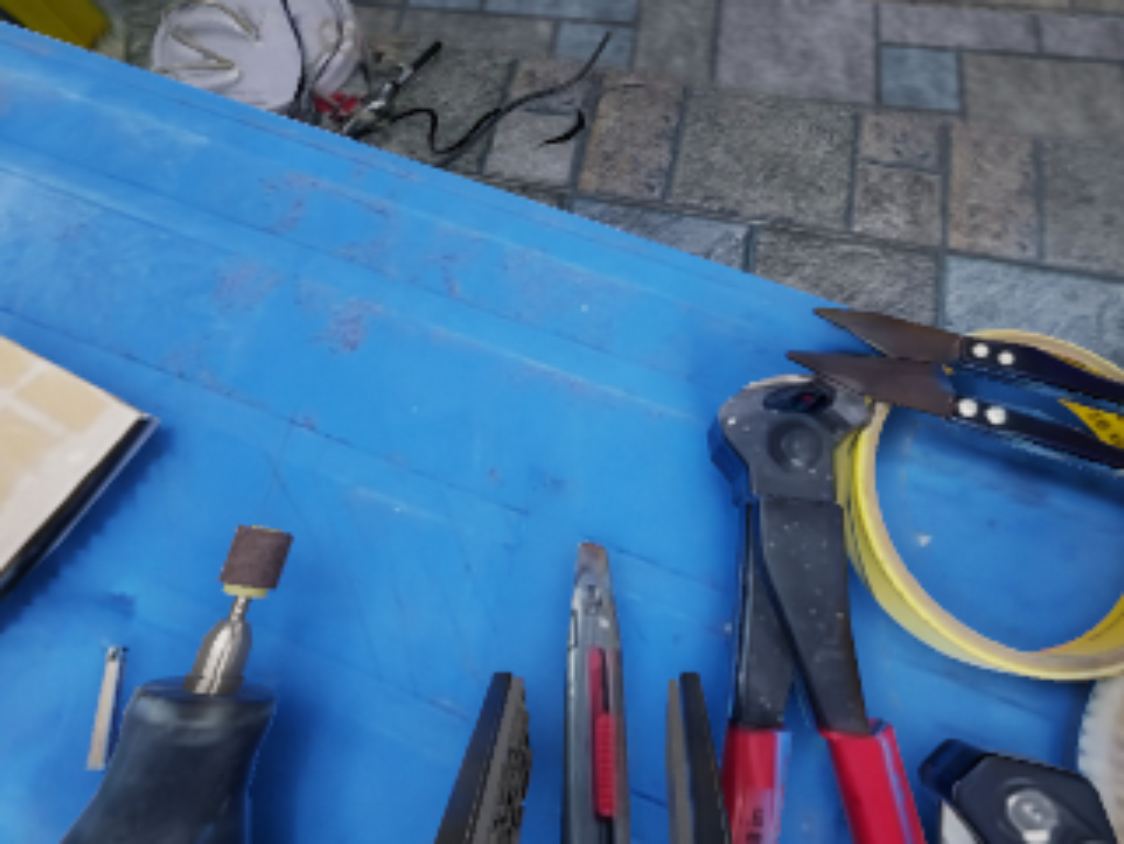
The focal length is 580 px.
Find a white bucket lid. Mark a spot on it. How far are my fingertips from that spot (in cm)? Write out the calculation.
Where the fingertips would meet: pixel (597, 719), depth ≈ 12.4 cm
White bucket lid: pixel (264, 68), depth ≈ 77.4 cm
Ahead = object depth - fingertip depth = 77.4 - 12.4 = 65.0 cm
Right of the fingertips ≈ -48.2 cm
Down from the fingertips ≈ -53.8 cm
Total distance = sqrt(ahead^2 + right^2 + down^2) = sqrt(65.0^2 + (-48.2)^2 + (-53.8)^2) = 97.2 cm
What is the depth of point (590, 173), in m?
0.80
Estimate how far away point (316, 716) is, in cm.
14.7
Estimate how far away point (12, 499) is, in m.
0.15
